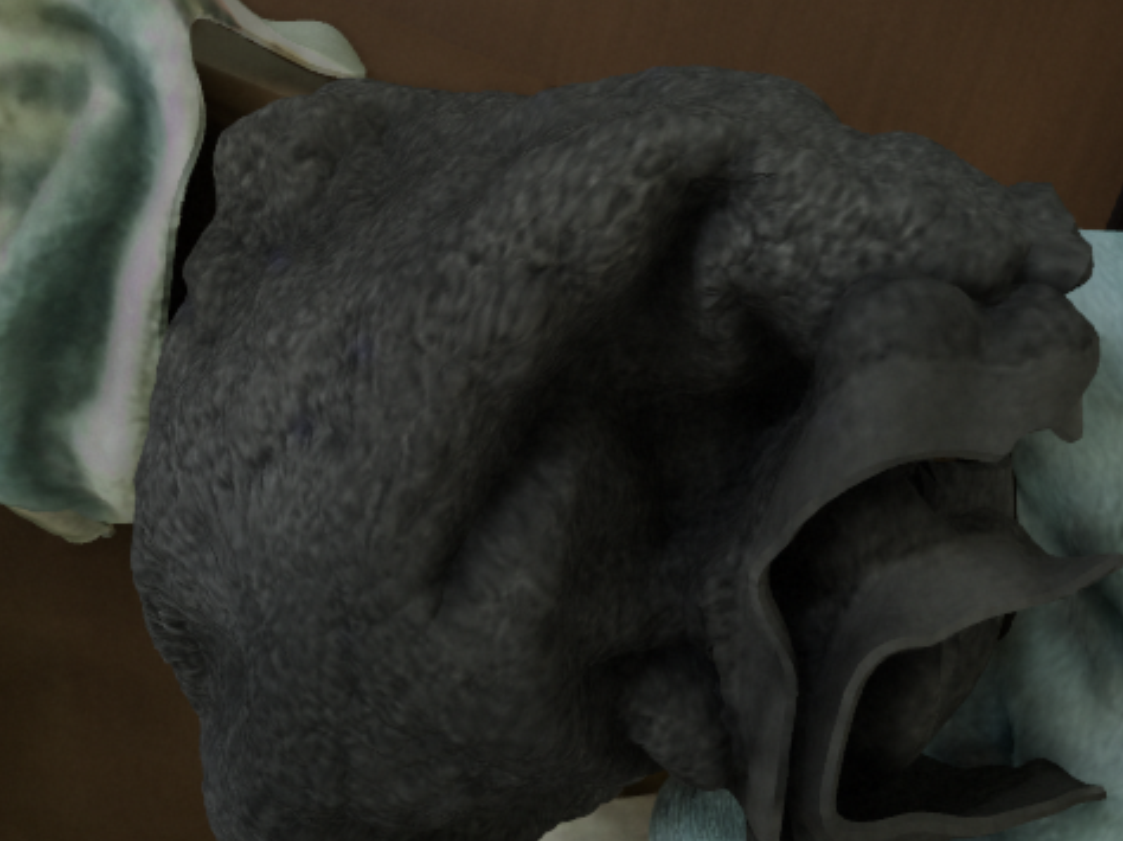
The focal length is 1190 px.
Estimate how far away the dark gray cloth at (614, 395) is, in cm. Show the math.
Physical size ≈ 13.3 cm
Edges: (588, 83), (647, 774)
Size in pixels = √((647 - 588)² + (774 - 83)²) = 694 px
Depth = focal length · physical size / size in pixels = 1190 · 13.3 / 694 = 22.8 cm
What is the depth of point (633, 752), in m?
0.232
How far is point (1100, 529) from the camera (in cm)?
26.4
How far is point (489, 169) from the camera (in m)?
0.211
